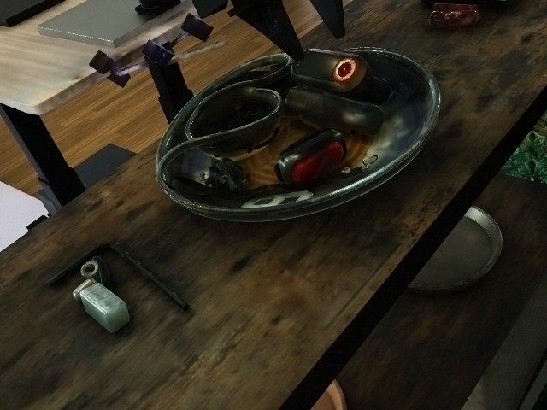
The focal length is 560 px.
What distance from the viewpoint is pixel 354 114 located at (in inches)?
20.26

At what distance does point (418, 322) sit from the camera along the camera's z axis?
0.791 meters

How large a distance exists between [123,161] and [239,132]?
4.454 ft

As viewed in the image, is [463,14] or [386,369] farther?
[386,369]

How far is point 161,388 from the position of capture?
381mm

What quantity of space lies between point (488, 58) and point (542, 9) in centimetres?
12.7

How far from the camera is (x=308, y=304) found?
1.330 ft

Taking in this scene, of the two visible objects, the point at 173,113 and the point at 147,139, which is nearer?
the point at 173,113

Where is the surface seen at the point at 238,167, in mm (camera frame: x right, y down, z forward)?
(-32, -34, 513)

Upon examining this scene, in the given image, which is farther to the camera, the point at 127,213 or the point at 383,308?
the point at 127,213

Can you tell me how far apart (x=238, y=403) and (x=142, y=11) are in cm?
83.7

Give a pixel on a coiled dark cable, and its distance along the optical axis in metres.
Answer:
(251, 114), 0.591 metres

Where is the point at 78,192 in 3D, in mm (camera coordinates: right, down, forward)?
(-466, -30, 1335)

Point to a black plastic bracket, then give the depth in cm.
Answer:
(235, 177), 51.7 cm

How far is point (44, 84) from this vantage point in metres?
0.910

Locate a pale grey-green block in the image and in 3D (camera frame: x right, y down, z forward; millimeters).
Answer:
(111,313), at (-122, 82, 423)

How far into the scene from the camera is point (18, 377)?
0.422 m

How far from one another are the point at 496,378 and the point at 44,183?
3.375 feet

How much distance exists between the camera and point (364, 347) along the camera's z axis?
2.564 feet

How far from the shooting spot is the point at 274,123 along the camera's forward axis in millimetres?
544
